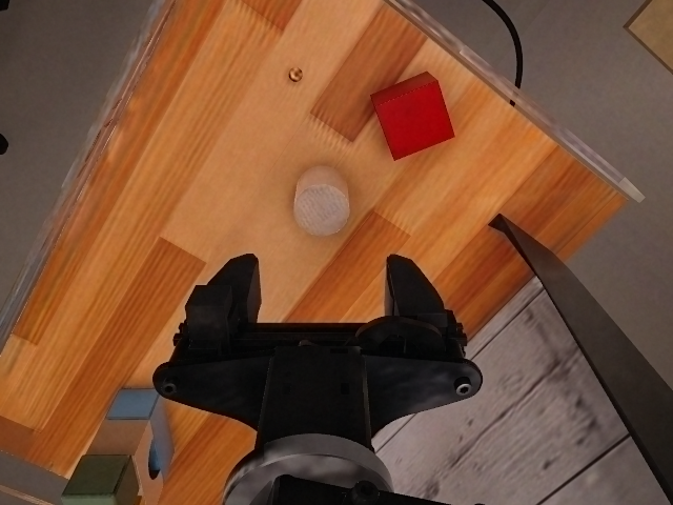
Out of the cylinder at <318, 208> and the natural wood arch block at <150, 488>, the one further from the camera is the natural wood arch block.
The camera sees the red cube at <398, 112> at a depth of two hundred forty-two millimetres.
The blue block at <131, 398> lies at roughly three hundred forty-five millimetres from the camera.
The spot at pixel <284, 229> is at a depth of three hundred one millimetres.
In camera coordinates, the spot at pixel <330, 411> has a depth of one hundred thirty-five millimetres.
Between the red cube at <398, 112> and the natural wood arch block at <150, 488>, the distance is two hundred seventy-six millimetres.
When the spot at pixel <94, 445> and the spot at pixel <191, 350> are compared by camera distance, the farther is the spot at pixel <94, 445>.
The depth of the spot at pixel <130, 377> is three hundred fifty millimetres.
